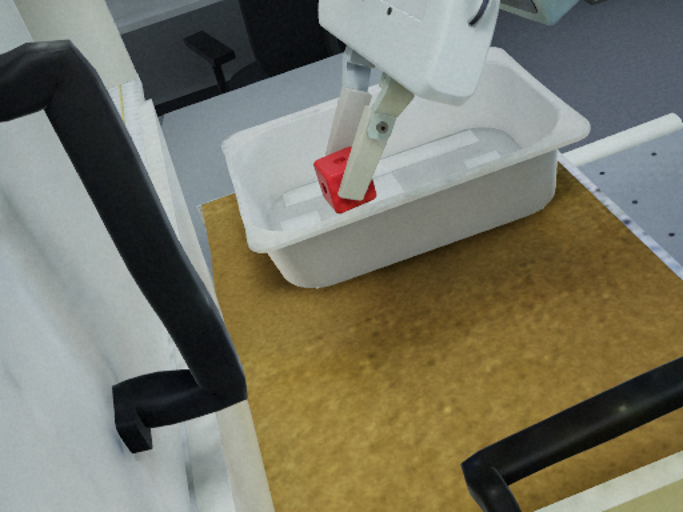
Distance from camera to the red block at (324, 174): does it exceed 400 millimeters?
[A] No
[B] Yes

[B] Yes

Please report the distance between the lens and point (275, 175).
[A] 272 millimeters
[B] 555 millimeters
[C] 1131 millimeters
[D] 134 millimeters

[C] 1131 millimeters

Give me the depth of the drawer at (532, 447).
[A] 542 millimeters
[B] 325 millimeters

[A] 542 millimeters

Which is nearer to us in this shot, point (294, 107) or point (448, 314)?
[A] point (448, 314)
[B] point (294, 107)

[A] point (448, 314)

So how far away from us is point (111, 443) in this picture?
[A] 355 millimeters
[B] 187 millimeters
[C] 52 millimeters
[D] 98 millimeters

[A] 355 millimeters

